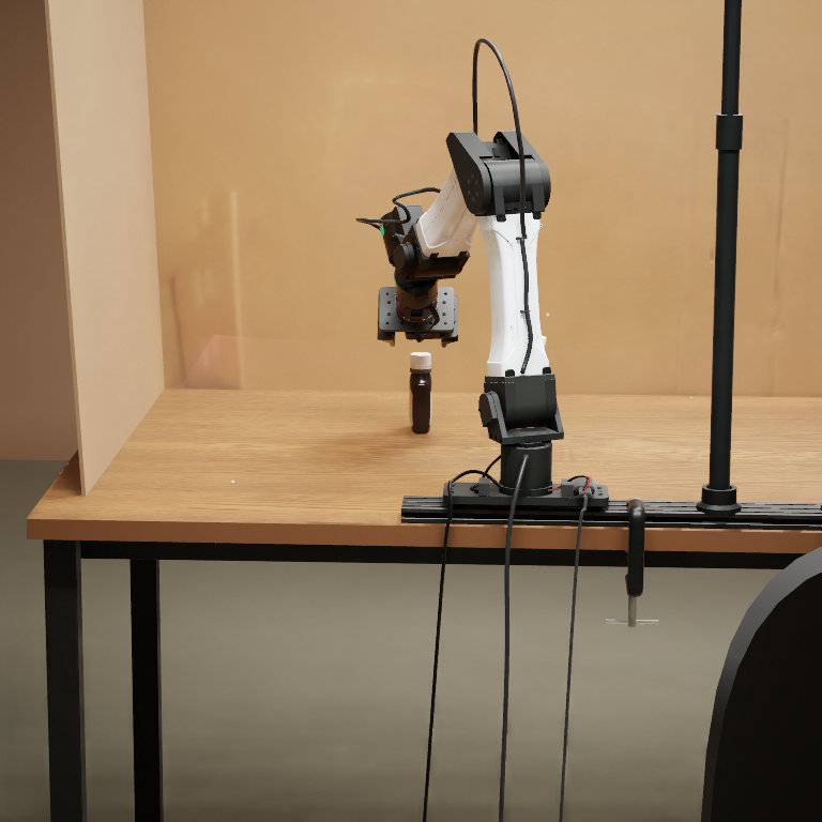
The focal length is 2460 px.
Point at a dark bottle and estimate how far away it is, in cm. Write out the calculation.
Position in the image: (420, 426)
Endpoints: (420, 367), (420, 434)
Size in the image = 434 - 367 = 67 px
Actual size: about 9.4 cm
Depth = focal length * actual size / size in the image = 2460 * 9.4 / 67 = 345.1 cm
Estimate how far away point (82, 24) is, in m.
3.20
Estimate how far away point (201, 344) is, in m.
3.76
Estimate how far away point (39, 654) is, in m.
4.88
